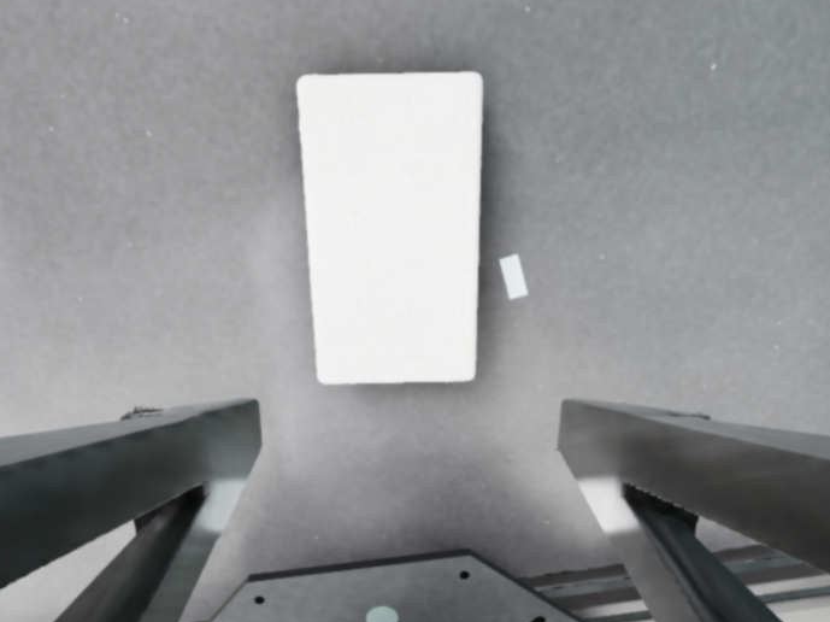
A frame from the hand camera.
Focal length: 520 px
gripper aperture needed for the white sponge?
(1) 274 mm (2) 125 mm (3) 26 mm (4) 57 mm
(4) 57 mm
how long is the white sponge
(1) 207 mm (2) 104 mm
(2) 104 mm
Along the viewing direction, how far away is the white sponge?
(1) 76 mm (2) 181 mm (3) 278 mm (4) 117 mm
(2) 181 mm
